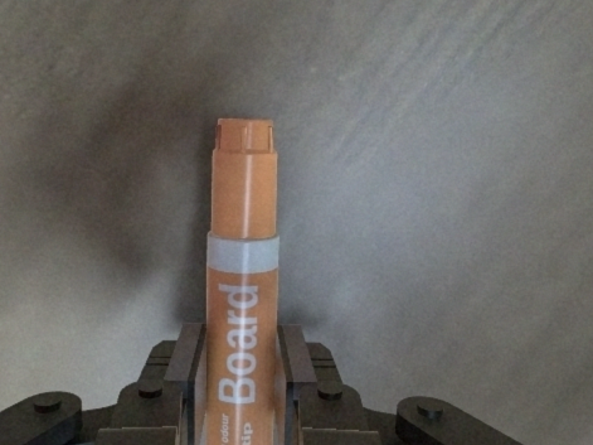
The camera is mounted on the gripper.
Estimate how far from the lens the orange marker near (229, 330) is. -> About 138 millimetres
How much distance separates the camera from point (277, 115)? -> About 159 millimetres
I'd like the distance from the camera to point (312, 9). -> About 155 millimetres
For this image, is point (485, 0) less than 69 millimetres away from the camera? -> No
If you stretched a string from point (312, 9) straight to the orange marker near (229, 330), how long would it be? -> About 89 millimetres
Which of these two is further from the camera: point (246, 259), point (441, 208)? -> Point (441, 208)
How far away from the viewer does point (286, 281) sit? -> About 168 millimetres
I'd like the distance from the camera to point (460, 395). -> About 178 millimetres
